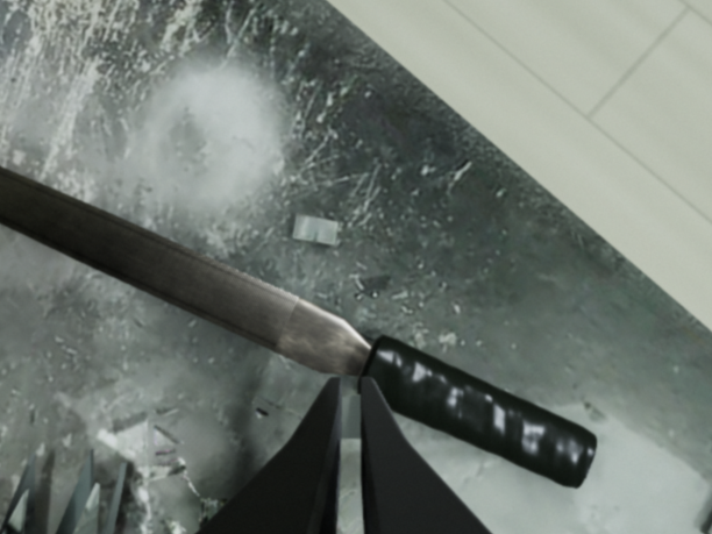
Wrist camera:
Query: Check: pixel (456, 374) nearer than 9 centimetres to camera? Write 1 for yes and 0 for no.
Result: 0
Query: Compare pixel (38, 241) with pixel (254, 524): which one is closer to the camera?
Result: Pixel (254, 524) is nearer the lens.
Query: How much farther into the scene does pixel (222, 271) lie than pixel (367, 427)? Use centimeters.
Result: Estimated 8 centimetres.
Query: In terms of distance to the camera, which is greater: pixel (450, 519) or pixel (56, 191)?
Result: It would be pixel (56, 191).
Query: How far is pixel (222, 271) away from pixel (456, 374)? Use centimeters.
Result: Roughly 10 centimetres.
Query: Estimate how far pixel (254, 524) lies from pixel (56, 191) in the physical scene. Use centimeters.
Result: I get 17 centimetres.
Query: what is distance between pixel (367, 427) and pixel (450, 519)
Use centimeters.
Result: roughly 3 centimetres
